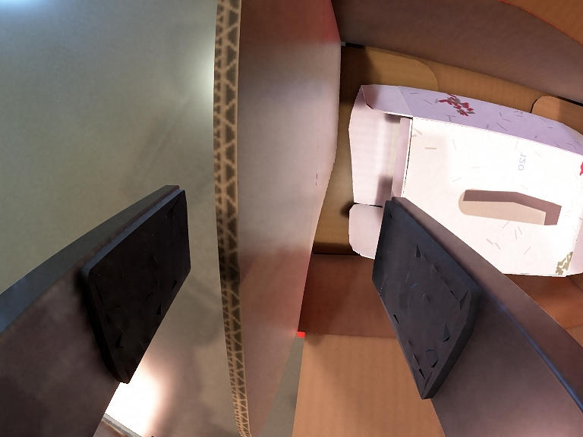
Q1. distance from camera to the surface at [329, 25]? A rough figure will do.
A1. 15 cm.

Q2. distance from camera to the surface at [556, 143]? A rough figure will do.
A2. 18 cm.

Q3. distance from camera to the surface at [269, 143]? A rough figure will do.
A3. 7 cm.

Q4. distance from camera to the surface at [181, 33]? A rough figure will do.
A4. 24 cm.

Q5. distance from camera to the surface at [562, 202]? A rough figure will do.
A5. 19 cm.

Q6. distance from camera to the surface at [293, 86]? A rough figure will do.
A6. 9 cm.

